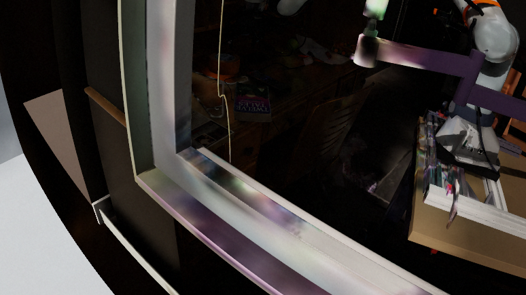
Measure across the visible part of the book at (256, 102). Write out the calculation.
Physical size ≈ 10.6 cm
Endpoints: (233, 101), (270, 103)
Size in the image = √((270 - 233)² + (103 - 101)²) = 37 px
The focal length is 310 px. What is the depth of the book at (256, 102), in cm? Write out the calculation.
Depth = focal length · physical size / size in the image = 310 · 10.6 / 37 = 88.8 cm
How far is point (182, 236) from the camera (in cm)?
89.5
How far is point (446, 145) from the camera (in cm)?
78.3
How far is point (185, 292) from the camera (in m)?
1.072
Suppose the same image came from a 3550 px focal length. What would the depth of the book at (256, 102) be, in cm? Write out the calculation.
Depth = focal length · physical size / size in the image = 3550 · 10.6 / 37 = 1017.0 cm
